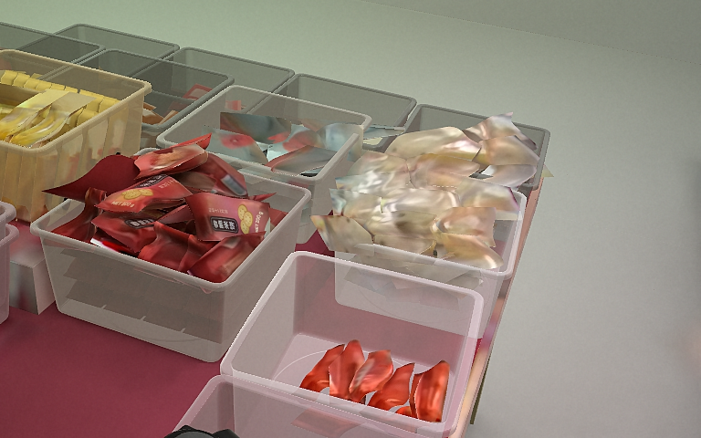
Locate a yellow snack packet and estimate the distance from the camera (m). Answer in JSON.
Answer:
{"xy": [58, 119], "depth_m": 1.142}

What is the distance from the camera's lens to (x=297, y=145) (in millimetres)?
1463

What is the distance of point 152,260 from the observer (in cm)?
104.2

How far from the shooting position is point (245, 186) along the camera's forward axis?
124.5 cm

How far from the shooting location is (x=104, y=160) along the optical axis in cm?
111.0

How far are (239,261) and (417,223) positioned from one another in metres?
0.364

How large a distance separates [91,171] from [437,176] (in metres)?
0.613

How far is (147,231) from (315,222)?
30.9 cm

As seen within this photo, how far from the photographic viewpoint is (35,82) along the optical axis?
1332mm

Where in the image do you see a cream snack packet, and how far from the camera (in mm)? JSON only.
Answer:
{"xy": [366, 203], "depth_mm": 1323}

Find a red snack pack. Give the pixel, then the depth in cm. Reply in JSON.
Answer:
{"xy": [176, 213], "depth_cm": 108.4}

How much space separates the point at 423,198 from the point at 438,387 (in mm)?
347

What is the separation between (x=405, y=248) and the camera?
4.259ft

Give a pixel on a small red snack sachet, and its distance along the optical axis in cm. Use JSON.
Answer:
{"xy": [396, 389], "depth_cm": 118.1}

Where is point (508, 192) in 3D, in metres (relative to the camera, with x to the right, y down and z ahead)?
(0.279, -0.046, 1.412)

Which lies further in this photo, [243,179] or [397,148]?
[397,148]

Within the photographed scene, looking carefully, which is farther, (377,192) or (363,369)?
(377,192)

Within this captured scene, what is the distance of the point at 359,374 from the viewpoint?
1188 mm

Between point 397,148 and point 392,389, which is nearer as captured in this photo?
point 392,389

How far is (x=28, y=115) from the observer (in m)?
1.129

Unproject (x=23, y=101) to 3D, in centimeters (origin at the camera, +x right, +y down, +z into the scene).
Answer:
(-49.5, -17.8, 121.3)
